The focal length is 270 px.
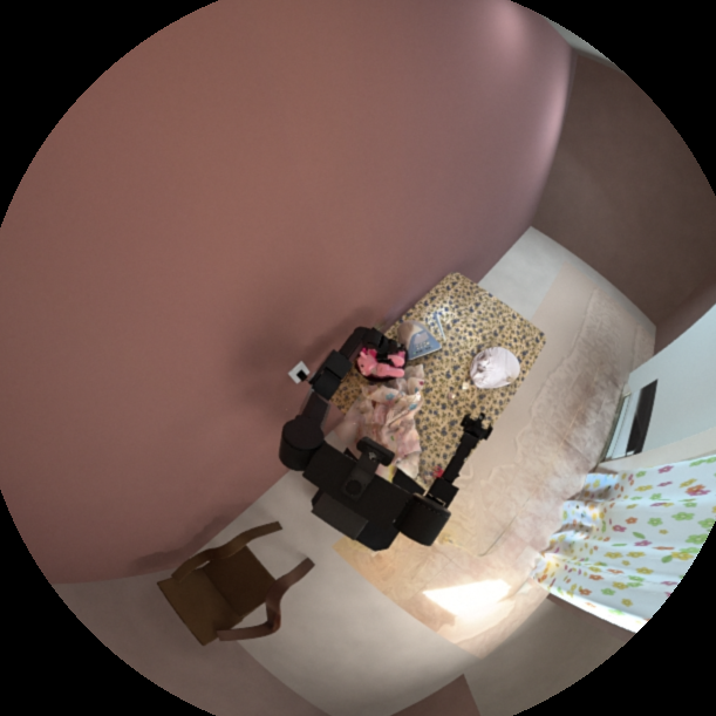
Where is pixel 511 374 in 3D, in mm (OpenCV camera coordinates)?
(842, 90, 1295)

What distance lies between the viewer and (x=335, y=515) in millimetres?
680

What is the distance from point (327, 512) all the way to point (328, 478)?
15.8 centimetres

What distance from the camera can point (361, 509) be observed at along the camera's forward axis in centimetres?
58.1

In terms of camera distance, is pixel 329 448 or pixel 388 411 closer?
pixel 329 448

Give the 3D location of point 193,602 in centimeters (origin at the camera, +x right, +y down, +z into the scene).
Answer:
(-102.7, 150.5, 91.6)

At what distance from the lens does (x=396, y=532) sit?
143.5 centimetres

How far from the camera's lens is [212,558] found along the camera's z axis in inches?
45.10

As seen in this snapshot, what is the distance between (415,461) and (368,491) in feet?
2.08

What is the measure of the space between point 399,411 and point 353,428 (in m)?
0.25

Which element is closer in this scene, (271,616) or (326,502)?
(326,502)

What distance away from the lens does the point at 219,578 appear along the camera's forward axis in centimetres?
119.1

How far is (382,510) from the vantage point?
1.884 feet

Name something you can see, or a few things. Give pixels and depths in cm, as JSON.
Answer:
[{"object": "brown chair", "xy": [209, 593], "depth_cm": 107.0}, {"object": "white bunched cloth", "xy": [493, 360], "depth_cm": 134.5}]

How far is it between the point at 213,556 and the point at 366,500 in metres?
1.36

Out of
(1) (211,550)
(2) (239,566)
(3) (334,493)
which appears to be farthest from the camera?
(2) (239,566)

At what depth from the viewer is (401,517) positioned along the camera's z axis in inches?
22.98

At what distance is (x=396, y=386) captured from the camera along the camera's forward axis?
132.5cm
